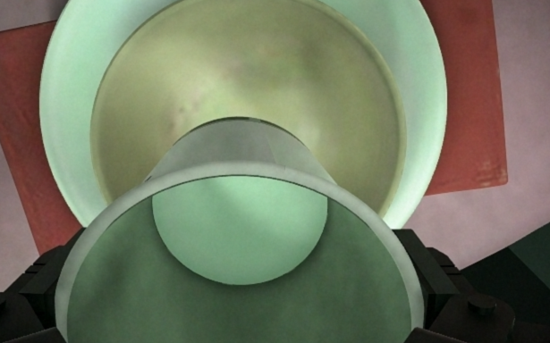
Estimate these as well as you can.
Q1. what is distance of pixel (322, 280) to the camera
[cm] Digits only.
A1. 17.3

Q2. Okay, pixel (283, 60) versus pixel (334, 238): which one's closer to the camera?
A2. pixel (334, 238)

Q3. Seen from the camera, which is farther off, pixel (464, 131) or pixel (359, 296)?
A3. pixel (464, 131)

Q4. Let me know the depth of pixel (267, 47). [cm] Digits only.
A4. 24.5

